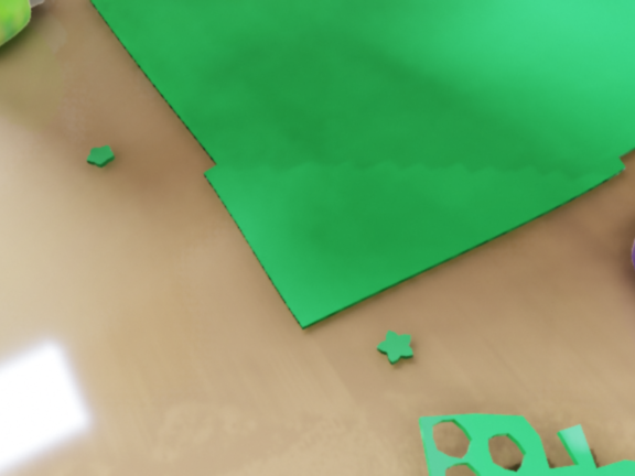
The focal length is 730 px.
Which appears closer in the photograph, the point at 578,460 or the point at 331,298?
the point at 578,460

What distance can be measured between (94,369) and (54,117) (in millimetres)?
84

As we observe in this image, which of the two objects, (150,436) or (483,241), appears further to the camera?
(483,241)

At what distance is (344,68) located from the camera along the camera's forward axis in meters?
0.21

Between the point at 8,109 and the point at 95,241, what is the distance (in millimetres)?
60

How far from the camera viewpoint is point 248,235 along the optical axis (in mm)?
170

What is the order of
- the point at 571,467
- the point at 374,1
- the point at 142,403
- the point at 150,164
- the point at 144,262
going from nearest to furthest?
the point at 571,467
the point at 142,403
the point at 144,262
the point at 150,164
the point at 374,1

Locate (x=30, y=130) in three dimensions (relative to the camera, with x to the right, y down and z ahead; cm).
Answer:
(-7.8, -2.9, 20.0)

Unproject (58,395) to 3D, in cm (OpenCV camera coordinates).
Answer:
(-5.2, 3.2, 14.9)

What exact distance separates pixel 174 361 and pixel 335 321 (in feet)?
0.11

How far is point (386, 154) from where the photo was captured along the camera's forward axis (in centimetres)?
18.3

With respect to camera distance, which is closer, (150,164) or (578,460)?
(578,460)

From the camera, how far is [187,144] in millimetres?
193

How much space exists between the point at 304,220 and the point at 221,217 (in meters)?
0.02

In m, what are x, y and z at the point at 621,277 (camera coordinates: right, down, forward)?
(0.066, 0.009, 0.157)

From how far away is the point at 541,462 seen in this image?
124 mm

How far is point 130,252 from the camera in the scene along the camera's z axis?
171mm

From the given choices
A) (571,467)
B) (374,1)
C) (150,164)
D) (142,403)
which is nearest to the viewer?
(571,467)

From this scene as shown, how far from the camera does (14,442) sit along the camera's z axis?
0.14 m

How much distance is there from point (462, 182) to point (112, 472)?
0.10m

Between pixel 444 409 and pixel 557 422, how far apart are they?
2.1 centimetres

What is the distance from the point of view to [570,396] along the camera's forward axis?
141 millimetres

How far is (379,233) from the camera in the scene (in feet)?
0.55
